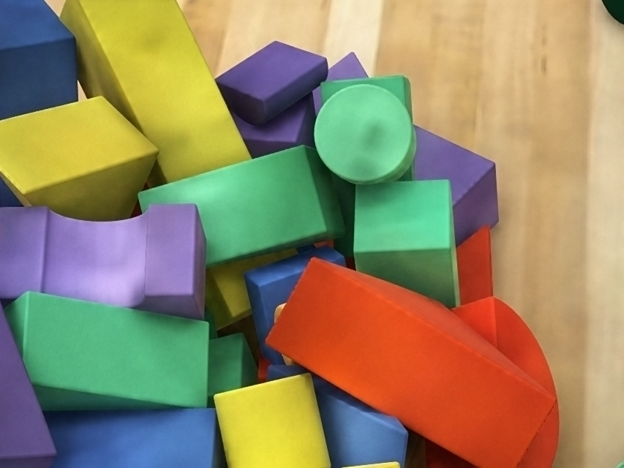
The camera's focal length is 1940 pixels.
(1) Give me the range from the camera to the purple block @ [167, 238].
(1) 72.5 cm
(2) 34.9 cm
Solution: (1)
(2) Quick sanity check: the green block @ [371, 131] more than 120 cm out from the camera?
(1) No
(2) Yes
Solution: (1)
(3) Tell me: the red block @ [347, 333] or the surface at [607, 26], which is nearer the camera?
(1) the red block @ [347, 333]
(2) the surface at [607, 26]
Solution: (1)
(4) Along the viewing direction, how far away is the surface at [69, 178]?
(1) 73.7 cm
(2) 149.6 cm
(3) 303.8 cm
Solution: (1)
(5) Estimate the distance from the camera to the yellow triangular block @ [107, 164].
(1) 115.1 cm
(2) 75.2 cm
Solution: (2)
